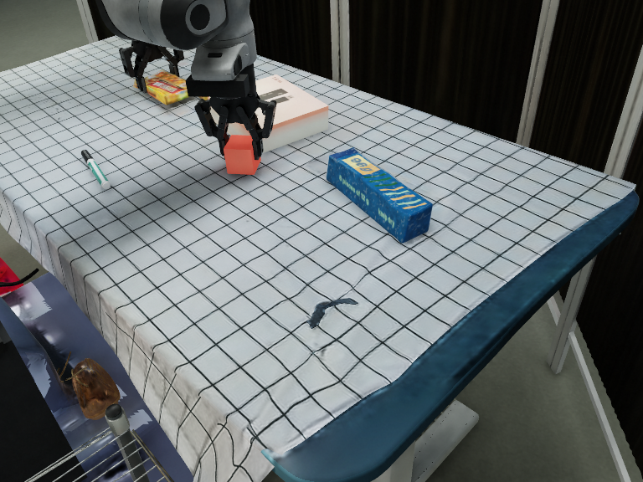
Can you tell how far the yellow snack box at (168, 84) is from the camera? 1.24 m.
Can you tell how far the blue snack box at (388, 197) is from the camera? 0.84 m.
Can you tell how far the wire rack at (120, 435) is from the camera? 0.77 m.
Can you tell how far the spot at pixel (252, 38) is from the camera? 0.86 m.
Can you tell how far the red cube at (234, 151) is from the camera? 0.96 m.
